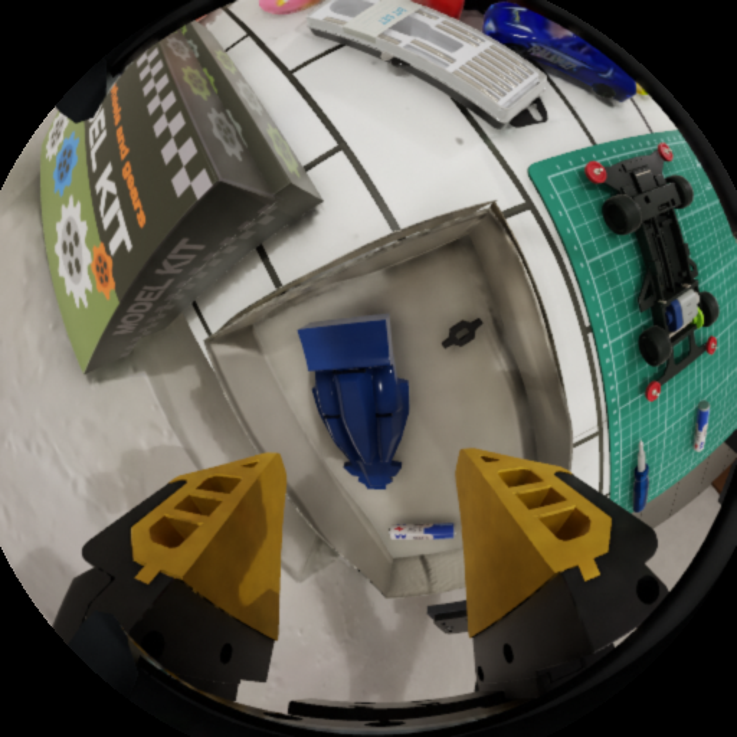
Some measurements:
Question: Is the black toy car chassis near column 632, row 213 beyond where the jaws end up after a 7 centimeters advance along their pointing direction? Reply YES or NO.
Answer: NO

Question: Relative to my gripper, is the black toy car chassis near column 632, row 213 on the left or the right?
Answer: right

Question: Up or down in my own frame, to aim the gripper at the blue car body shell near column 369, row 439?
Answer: down

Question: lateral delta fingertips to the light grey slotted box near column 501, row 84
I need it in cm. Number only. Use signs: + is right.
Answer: +6.3

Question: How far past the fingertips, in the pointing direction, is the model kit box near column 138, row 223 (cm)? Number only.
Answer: 1.8

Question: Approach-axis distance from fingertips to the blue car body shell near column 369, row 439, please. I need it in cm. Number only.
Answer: 4.9

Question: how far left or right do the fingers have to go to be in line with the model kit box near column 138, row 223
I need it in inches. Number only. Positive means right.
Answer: -3.3

